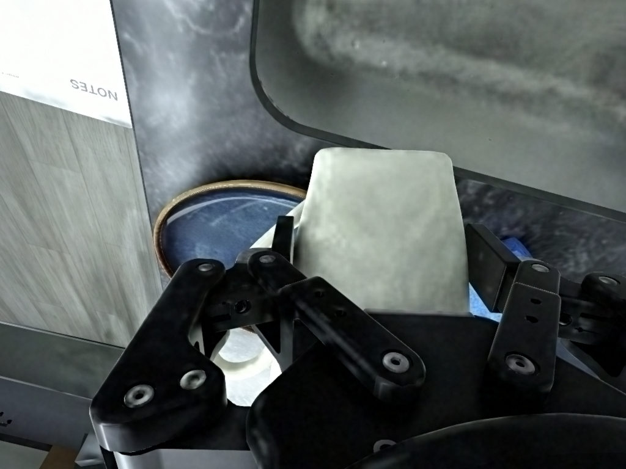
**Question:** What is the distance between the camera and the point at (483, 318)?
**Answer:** About 3.9 inches

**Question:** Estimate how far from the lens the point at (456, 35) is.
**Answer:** About 12.7 inches

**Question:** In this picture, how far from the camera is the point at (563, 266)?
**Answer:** About 12.0 inches

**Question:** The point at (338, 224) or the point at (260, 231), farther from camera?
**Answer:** The point at (260, 231)

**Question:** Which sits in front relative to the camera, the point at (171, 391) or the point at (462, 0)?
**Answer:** The point at (171, 391)

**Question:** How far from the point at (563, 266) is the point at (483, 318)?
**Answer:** About 10.3 inches

